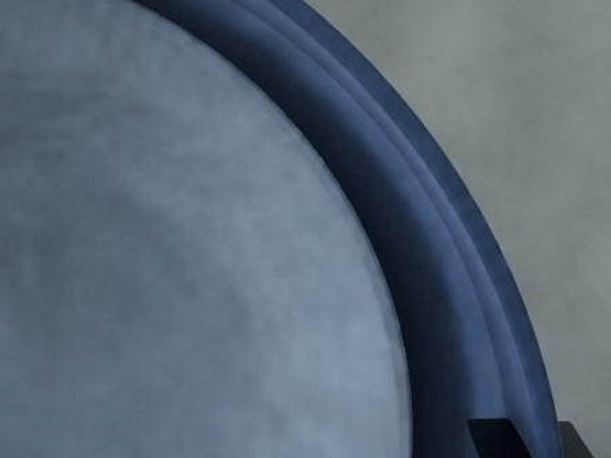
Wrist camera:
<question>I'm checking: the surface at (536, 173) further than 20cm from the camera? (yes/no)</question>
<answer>yes</answer>
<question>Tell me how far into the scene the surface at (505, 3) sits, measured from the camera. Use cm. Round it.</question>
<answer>The camera depth at the surface at (505, 3) is 28cm.</answer>
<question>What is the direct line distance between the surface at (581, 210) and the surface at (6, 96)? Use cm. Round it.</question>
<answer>Measured in 3D, the distance from the surface at (581, 210) to the surface at (6, 96) is 15cm.</answer>
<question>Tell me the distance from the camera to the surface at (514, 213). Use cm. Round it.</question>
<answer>The depth of the surface at (514, 213) is 29cm.</answer>
